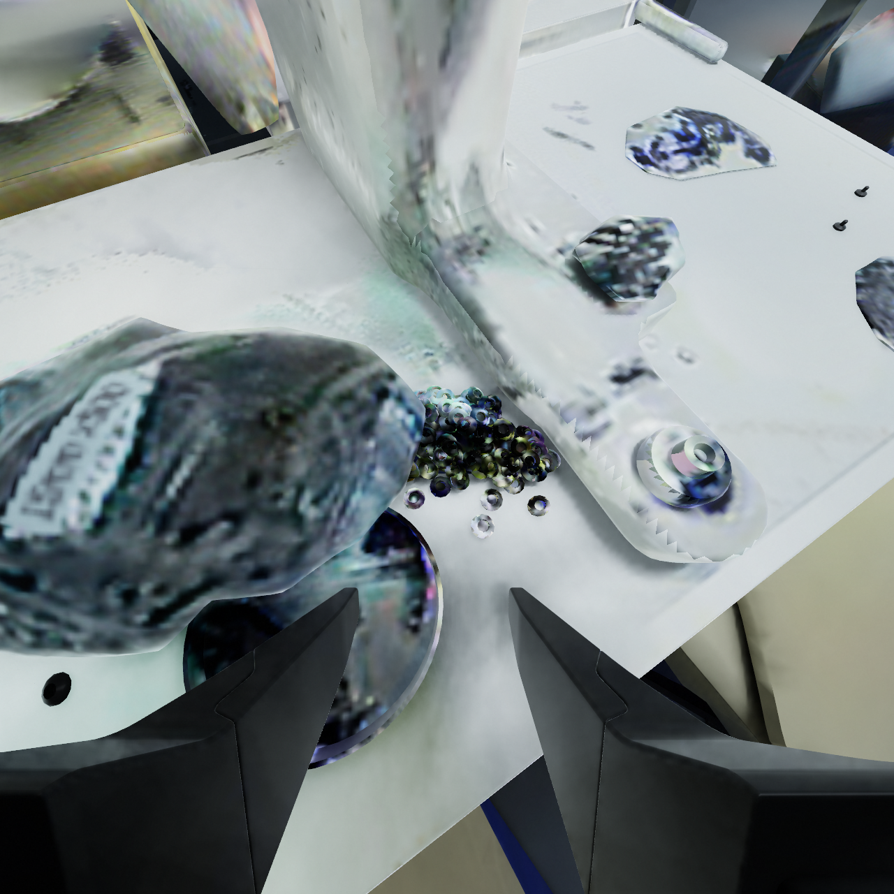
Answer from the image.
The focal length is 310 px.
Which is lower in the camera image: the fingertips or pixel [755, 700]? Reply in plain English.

Pixel [755, 700] is lower in the camera image.

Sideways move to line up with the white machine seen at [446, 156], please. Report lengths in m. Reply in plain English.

The sideways correction needed to align the end effector with the white machine seen at [446, 156] is 0.004 m right.

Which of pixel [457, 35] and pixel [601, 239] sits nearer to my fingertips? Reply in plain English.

Among pixel [457, 35] and pixel [601, 239], the end effector's fingertips are closer to pixel [601, 239].

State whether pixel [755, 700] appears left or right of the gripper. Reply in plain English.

Horizontally, pixel [755, 700] is offset from the gripper to the right.

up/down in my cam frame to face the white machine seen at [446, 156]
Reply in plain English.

To line up on the white machine seen at [446, 156], the camera view shows the gripper should go up.

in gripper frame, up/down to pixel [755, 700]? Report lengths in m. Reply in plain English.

In the gripper frame, the vertical correction needed to align with pixel [755, 700] is 0.197 m down.

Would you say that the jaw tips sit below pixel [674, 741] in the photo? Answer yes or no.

No.

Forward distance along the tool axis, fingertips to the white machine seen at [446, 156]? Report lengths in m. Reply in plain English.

In the pointing direction, the distance still to close between the jaws and the white machine seen at [446, 156] is 0.063 m.

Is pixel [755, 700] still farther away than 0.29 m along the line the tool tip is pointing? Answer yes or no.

No

